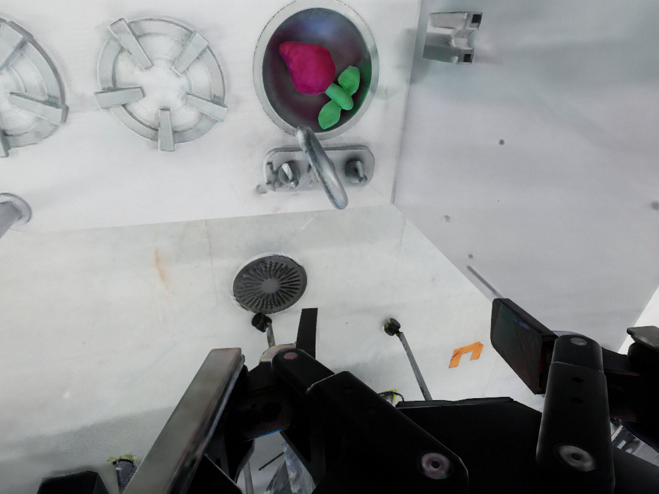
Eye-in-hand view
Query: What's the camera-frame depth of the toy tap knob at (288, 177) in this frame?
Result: 0.468m
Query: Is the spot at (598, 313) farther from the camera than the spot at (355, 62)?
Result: no
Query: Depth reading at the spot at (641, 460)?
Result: 0.074m
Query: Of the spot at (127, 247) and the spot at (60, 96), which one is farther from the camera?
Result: the spot at (127, 247)
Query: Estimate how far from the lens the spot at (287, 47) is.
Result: 0.458m
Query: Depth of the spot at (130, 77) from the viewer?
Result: 0.414m
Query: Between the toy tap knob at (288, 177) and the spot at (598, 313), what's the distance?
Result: 0.346m
